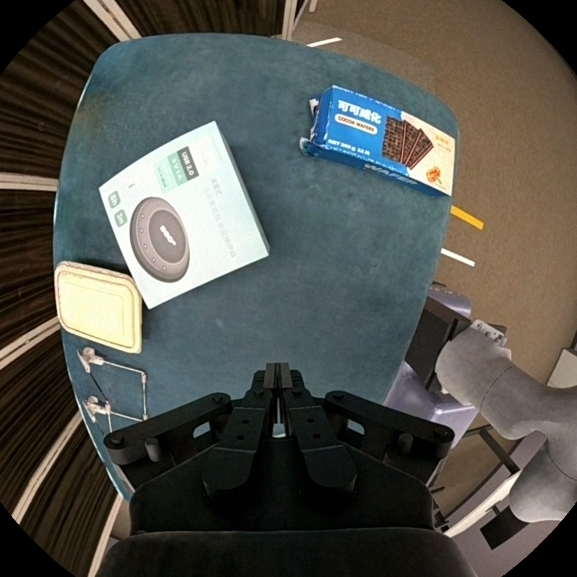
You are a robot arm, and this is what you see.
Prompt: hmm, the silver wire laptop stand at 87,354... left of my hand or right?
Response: left

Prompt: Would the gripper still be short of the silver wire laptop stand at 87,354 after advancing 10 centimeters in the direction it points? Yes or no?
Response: yes

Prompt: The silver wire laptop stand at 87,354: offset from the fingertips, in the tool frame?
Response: left by 36.4 centimeters, down by 8.5 centimeters, forward by 21.5 centimeters

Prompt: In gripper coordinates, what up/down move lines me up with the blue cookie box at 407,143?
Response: up by 24.5 centimeters

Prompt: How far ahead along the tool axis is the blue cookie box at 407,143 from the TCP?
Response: 14.4 centimeters

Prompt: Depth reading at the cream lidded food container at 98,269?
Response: 28.7 centimeters

